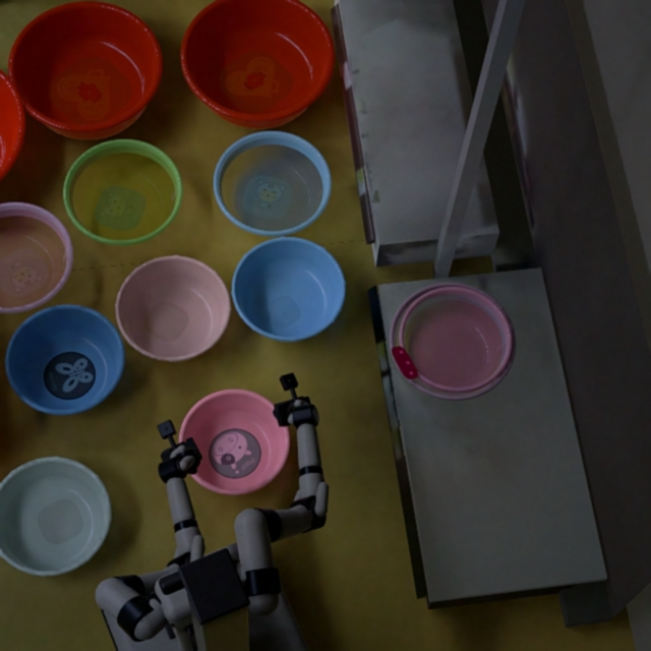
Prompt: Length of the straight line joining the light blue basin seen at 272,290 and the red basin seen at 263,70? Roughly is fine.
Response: Around 0.8 m

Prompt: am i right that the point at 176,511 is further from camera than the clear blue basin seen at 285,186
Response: No

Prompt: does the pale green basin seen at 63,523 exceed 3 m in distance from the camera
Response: Yes

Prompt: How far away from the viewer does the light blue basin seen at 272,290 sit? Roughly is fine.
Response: Around 4.5 m

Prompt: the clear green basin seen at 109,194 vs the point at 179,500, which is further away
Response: The clear green basin seen at 109,194

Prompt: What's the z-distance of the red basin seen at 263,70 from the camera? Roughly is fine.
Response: Around 4.9 m

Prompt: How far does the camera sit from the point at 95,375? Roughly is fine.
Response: Around 4.4 m

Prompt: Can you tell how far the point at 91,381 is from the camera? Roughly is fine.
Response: Around 4.4 m

